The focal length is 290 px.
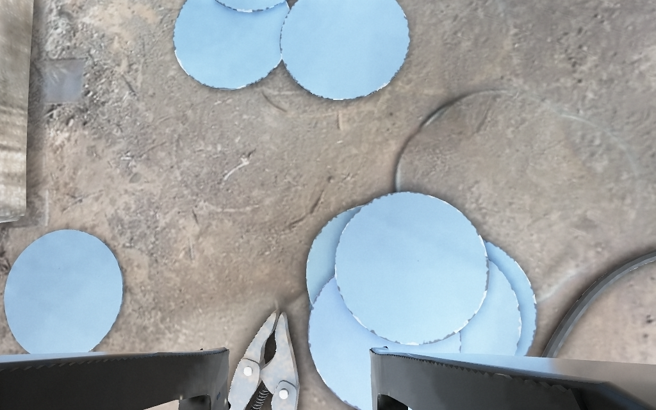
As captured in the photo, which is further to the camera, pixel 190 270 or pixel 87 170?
pixel 87 170

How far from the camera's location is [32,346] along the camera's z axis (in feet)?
0.85

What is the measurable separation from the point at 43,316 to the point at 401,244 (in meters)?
0.33

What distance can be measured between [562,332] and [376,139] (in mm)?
206

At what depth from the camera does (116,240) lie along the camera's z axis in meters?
0.26

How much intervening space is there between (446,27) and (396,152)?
0.398 ft

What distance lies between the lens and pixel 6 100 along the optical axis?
25.1 centimetres

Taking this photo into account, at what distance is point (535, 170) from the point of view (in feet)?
0.77

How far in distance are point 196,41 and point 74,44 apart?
13.2cm

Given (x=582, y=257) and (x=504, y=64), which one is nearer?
(x=582, y=257)

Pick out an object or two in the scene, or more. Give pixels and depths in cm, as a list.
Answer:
- grey locking pliers (286,390): 22.0 cm
- dark grey power cord (635,263): 21.3 cm
- light blue round metal disc (79,298): 25.8 cm

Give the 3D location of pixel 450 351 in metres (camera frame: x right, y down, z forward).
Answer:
(0.093, 0.111, 0.216)

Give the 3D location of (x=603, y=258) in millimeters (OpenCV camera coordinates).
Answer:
(215, 42, 223)

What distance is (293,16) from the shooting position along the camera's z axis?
0.27m

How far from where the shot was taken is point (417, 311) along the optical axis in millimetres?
219

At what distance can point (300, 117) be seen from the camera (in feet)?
0.85

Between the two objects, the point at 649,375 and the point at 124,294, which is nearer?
the point at 649,375

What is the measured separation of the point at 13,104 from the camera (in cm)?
25.6
